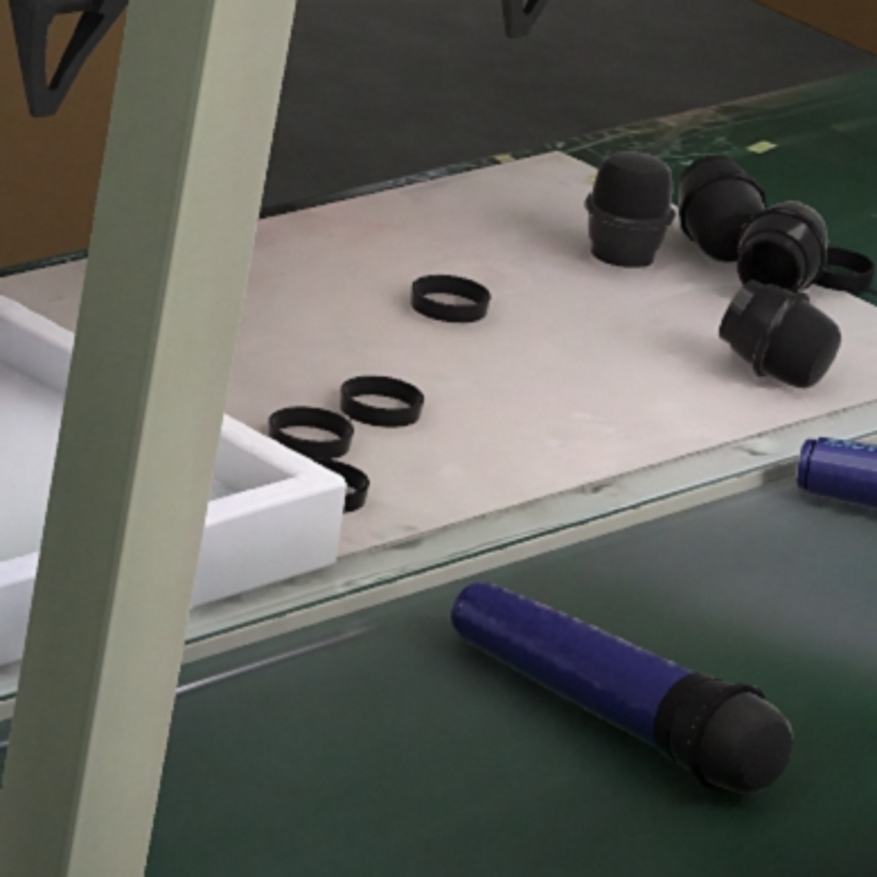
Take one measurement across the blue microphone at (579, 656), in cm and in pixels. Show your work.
Real size: about 3.6 cm
Edge pixels: (561, 696), (594, 626)
Size in pixels = sqrt((594 - 561)^2 + (696 - 626)^2) = 77 px
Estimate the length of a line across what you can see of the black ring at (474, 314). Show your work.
Real size: about 4.6 cm
Edge pixels: (410, 298), (490, 298)
Size in pixels = 490 - 410 = 80 px
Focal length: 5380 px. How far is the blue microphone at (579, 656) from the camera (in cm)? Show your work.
Depth = focal length * real size / size in pixels = 5380 * 3.6 / 77 = 251.5 cm
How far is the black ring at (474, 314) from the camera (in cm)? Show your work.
Depth = focal length * real size / size in pixels = 5380 * 4.6 / 80 = 309.3 cm
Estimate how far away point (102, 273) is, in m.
1.763
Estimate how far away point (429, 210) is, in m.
3.079
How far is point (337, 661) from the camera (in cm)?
255.2
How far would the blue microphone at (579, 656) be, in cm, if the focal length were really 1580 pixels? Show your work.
Depth = focal length * real size / size in pixels = 1580 * 3.6 / 77 = 73.9 cm
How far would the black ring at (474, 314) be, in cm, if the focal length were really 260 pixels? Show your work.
Depth = focal length * real size / size in pixels = 260 * 4.6 / 80 = 14.9 cm
